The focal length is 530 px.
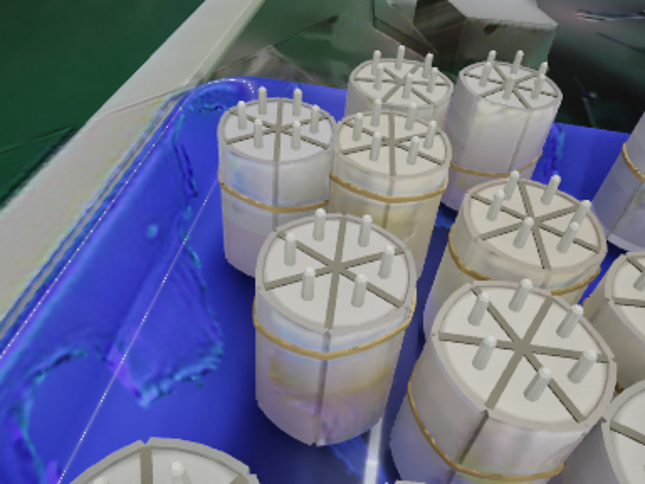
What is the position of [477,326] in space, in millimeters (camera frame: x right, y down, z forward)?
(35, 19, 118)

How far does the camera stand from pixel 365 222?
0.128 meters

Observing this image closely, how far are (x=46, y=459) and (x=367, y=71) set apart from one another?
0.167 metres

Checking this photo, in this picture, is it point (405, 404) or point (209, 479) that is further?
point (405, 404)

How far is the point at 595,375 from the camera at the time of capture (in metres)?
0.110

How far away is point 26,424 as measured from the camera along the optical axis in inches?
5.54

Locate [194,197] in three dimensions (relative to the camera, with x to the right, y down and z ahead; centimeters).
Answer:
(-5.5, -1.9, 22.7)

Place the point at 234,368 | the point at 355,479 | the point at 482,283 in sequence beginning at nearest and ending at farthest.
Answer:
1. the point at 482,283
2. the point at 355,479
3. the point at 234,368

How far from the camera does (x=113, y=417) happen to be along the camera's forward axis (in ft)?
0.518

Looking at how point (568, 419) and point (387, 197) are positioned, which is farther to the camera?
point (387, 197)

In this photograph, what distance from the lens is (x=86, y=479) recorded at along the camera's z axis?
8.8cm

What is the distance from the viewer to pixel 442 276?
0.162 metres

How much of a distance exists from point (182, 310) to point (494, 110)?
0.442ft

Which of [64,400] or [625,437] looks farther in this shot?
[64,400]

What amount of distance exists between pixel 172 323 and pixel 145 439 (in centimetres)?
4.2

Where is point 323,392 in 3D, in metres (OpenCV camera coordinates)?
(0.000, 0.037, 0.129)

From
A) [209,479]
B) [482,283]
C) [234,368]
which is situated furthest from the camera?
[234,368]

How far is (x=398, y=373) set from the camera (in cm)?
17.4

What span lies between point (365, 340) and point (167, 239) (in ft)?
0.379

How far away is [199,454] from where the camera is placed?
0.093 meters

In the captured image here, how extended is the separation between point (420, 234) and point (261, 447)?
84mm

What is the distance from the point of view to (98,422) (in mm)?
157
